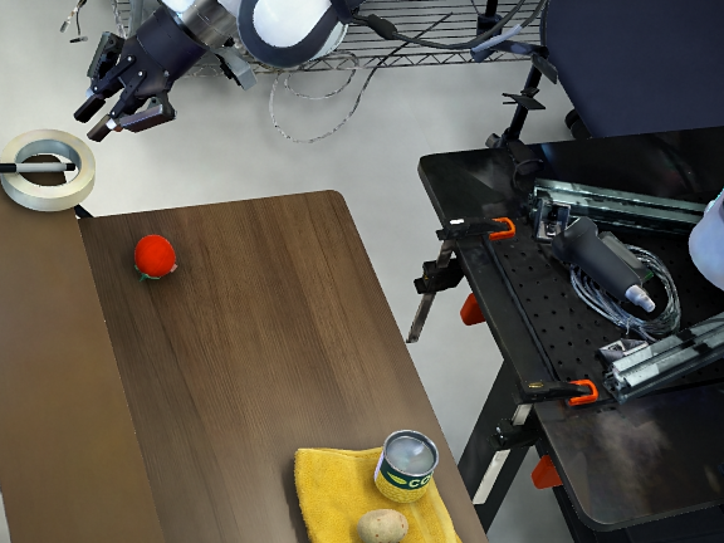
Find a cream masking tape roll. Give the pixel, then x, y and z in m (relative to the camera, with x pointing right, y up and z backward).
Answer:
[57, 146], at (-0.372, 0.153, -1.763)

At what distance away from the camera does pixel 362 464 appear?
171.6 cm

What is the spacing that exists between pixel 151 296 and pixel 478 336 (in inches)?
43.87

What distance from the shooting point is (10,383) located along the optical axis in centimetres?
155.3

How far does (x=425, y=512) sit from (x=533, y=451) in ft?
3.328

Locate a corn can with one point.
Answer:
(404,451)

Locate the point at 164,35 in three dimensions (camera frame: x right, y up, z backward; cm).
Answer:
(-22.3, 26.5, -162.9)

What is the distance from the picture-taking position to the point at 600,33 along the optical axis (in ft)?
8.946

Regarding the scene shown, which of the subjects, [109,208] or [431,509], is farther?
[109,208]

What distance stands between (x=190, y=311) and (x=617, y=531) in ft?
2.822

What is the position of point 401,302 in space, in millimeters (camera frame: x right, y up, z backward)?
(78, -60, -2841)

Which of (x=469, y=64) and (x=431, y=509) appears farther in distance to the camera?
(x=469, y=64)

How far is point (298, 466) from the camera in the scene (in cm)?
166.6

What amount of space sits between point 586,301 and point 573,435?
20.0cm

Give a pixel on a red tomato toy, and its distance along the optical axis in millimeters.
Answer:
[160, 263], 1815 millimeters

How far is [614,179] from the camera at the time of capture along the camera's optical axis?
80.26 inches

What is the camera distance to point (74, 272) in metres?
1.665

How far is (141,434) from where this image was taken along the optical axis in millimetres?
1695

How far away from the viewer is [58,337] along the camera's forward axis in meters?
1.603

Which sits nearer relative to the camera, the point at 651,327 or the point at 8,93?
the point at 651,327
